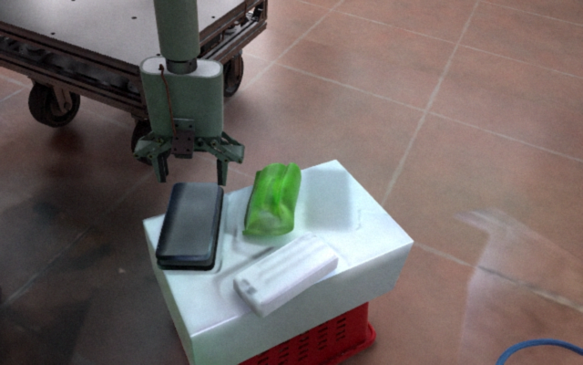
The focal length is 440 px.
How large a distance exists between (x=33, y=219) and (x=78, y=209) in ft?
0.34

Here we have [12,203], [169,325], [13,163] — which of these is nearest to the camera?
[169,325]

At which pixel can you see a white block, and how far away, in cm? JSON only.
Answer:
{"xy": [273, 274], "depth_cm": 57.9}

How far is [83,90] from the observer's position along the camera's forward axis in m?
1.05

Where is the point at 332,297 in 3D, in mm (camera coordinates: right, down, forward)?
(61, 172, 663)

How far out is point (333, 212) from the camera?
71.3 cm

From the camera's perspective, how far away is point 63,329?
88.2 cm

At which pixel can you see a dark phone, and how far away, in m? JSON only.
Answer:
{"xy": [196, 221], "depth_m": 0.650}

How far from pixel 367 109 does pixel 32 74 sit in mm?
1005

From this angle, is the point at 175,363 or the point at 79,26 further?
the point at 79,26

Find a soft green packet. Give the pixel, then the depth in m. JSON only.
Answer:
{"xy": [273, 199], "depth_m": 0.652}

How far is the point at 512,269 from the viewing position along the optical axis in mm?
1082

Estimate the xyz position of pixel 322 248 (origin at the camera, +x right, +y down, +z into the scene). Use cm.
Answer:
(4.4, 9.2, 61.6)

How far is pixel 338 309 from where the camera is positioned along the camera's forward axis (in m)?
0.70

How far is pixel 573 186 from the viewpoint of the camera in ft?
4.35

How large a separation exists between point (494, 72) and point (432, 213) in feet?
3.00

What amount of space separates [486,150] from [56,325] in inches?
50.38

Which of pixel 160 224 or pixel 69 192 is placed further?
pixel 69 192

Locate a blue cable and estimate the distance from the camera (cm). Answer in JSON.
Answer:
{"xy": [525, 344], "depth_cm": 91.9}

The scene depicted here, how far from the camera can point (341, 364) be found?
2.877ft

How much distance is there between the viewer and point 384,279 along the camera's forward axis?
2.352 feet
